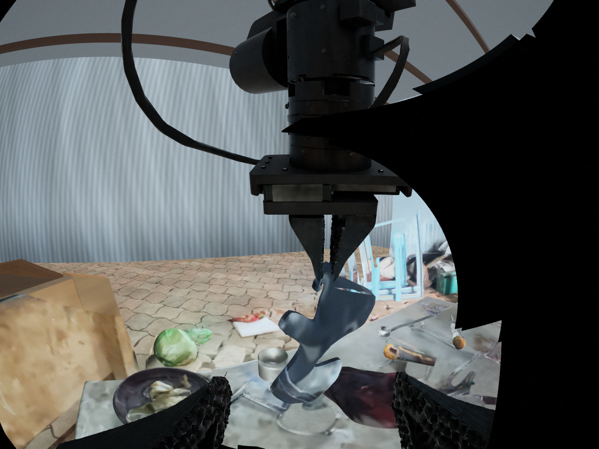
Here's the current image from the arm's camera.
Depth of the orange tipped screwdriver at 393,353 from the viewer, in centimetres? -> about 38.3 cm
Work out whether point 134,442 or point 302,20 is the more distant one. -> point 302,20
Find which of point 354,395 and point 280,166 lies farther from the camera. -> point 354,395
Where along the depth axis is point 504,277, counting from the camera, in centimetres? -> about 1.2 cm
Camera-to-point 301,26 range, in centimetres? -> about 11.0 cm
Depth of point 234,63 from the viewer, in centimetres? -> about 17.8 cm
Please determine how far apart point 134,442 and the orange tipped screwdriver at 393,353 are. I need it in centimetres. -> about 44.4 cm
